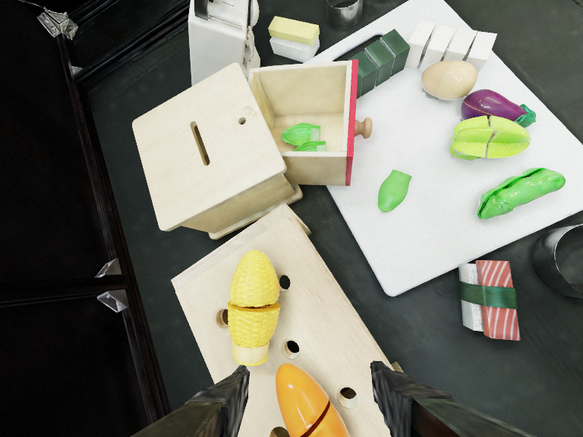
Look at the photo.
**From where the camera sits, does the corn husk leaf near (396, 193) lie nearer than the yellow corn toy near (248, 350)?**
no

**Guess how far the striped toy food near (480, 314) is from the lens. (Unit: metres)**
about 0.247 m

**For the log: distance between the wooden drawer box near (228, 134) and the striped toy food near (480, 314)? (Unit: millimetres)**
about 327 mm

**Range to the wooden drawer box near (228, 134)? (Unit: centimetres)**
about 25.7 cm

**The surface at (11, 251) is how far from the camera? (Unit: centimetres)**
about 27.1 cm

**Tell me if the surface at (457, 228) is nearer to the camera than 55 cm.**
yes

